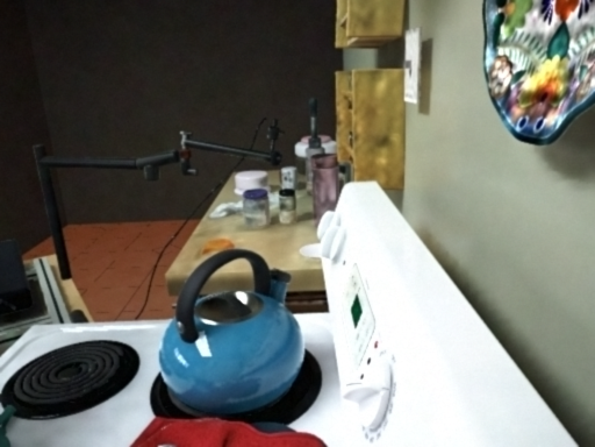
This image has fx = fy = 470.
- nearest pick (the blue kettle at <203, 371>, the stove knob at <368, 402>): The stove knob
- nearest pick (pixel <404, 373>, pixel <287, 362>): Pixel <404, 373>
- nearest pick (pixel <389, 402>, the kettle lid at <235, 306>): Pixel <389, 402>
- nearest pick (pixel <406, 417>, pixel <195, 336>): Pixel <406, 417>
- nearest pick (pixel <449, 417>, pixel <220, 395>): Pixel <449, 417>
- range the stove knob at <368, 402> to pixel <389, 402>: 0.7 inches
